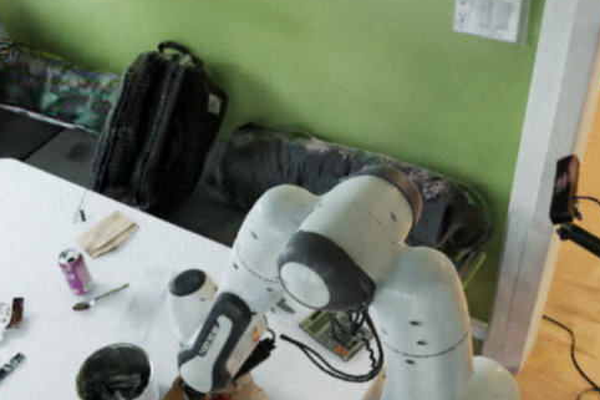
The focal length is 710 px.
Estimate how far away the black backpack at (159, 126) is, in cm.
228.8
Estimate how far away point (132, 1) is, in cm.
242.9
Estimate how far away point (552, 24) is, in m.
1.528
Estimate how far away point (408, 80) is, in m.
1.912
